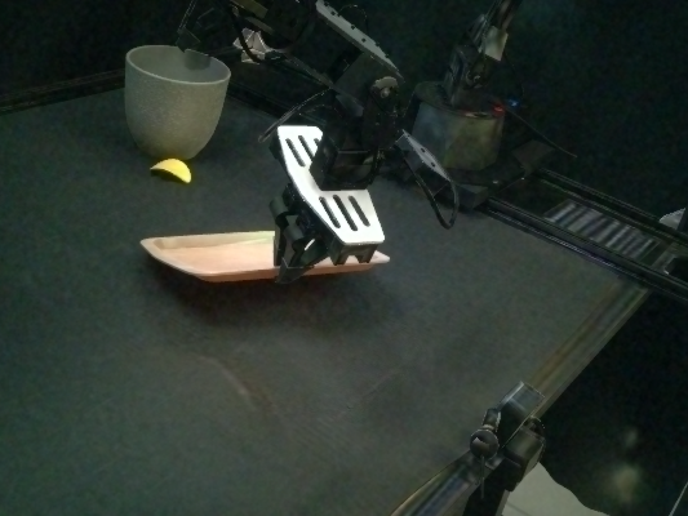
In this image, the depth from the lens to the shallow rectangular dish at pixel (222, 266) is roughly 949mm.
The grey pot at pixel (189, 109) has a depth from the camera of 1160mm.
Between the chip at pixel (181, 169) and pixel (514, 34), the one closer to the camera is the chip at pixel (181, 169).
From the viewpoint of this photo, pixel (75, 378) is 812mm away.
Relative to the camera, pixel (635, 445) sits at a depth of 1521mm.
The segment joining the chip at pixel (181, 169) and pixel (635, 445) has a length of 829mm.
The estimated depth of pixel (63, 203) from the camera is 1063mm.
